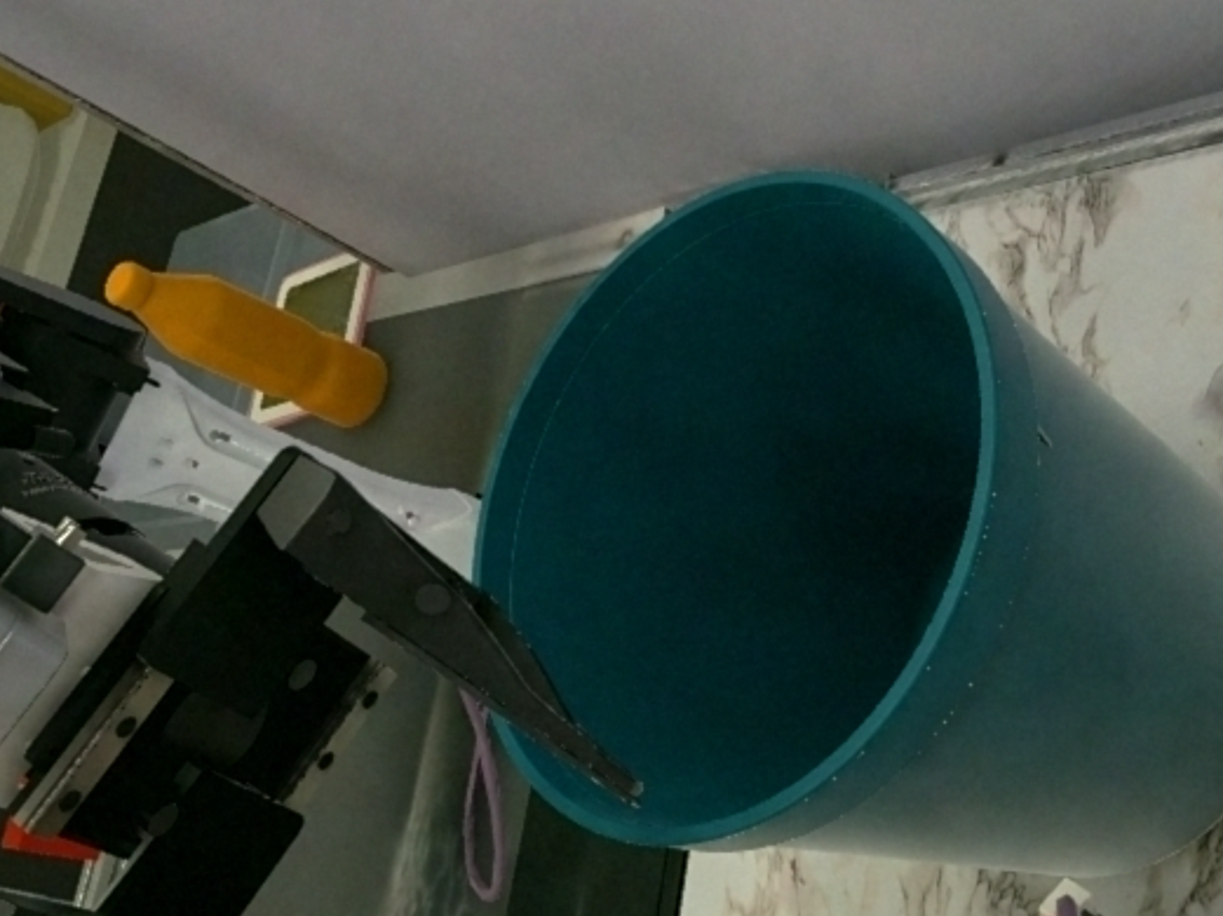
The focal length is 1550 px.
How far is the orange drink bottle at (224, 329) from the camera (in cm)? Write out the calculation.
Actual size: about 22.9 cm
Opposite edges: (110, 276), (380, 402)
Size in the image = sqrt((380 - 110)^2 + (402 - 276)^2) = 298 px
Depth = focal length * actual size / size in the image = 1550 * 22.9 / 298 = 119.1 cm
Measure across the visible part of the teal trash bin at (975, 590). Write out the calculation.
Actual size: about 22.3 cm
Opposite edges: (864, 856), (908, 204)
Size in the image = sqrt((908 - 864)^2 + (856 - 204)^2) = 653 px
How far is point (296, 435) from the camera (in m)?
1.294
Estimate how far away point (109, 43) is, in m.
1.006
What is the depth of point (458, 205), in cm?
112.7
